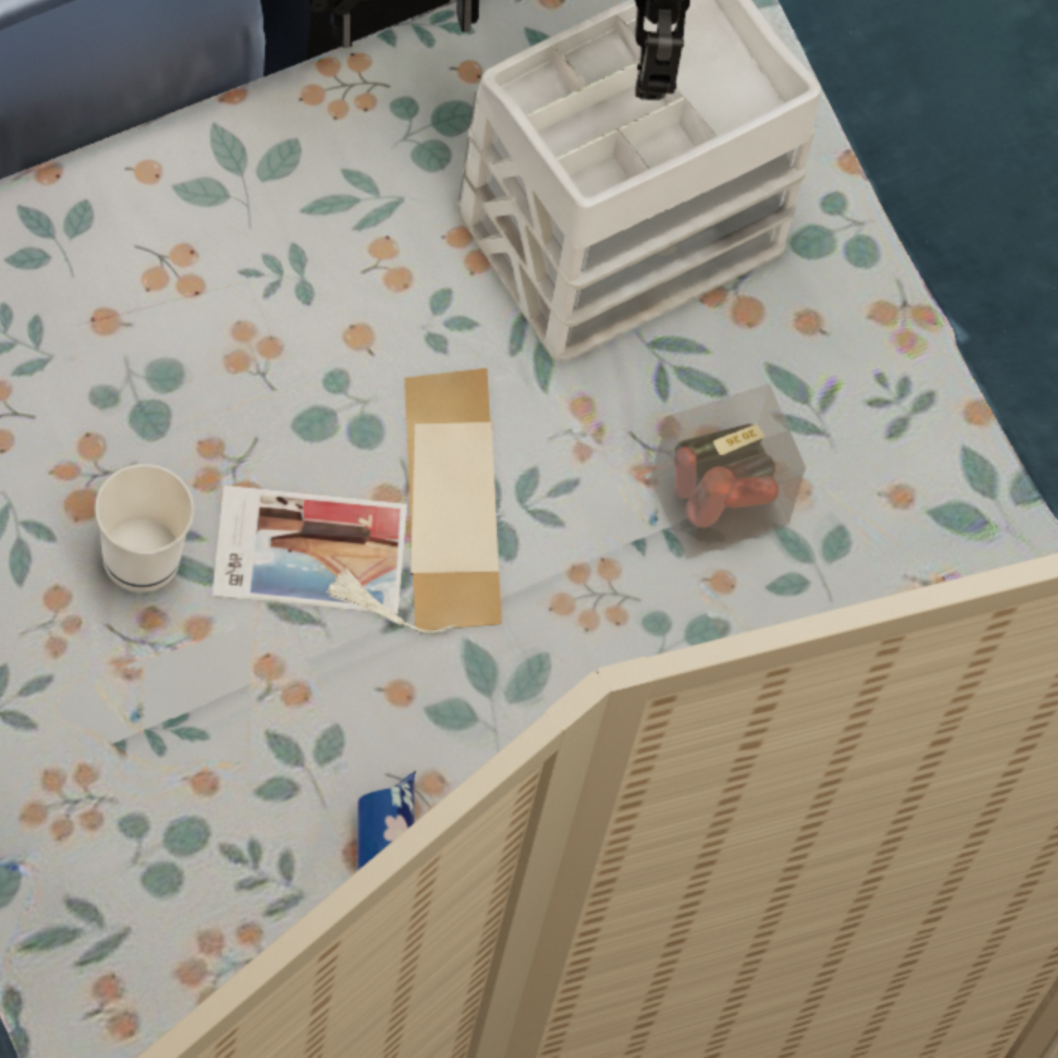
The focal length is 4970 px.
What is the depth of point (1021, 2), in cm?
408.0
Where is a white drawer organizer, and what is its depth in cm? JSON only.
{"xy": [645, 237], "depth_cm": 378.2}
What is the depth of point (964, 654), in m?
2.851
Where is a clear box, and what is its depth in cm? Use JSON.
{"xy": [708, 463], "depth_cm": 372.4}
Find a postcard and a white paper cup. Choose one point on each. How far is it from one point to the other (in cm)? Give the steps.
Postcard: at (304, 555), depth: about 378.0 cm
White paper cup: at (151, 514), depth: about 376.9 cm
Offset across the image: about 11.9 cm
Depth offset = 378.0 - 376.9 = 1.1 cm
Total distance = sqrt(offset across the image^2 + depth offset^2) = sqrt(11.9^2 + 1.1^2) = 12.0 cm
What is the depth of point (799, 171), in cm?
383.2
